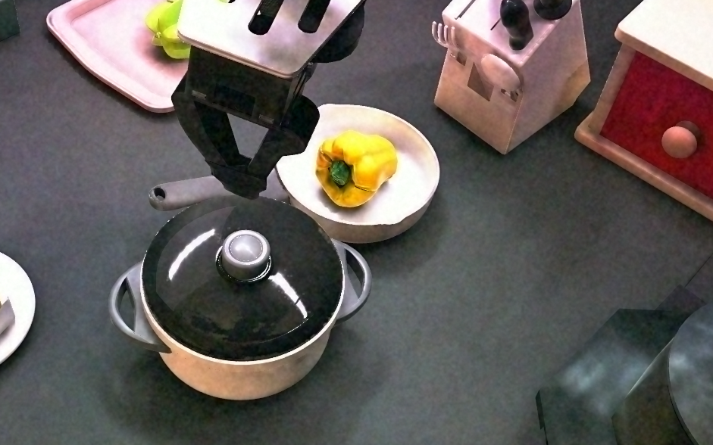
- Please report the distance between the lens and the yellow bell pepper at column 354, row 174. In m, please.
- 0.595 meters
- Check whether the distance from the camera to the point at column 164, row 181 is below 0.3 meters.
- No
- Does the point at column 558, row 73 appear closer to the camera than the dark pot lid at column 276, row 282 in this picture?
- No
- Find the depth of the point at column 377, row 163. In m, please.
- 0.600 meters
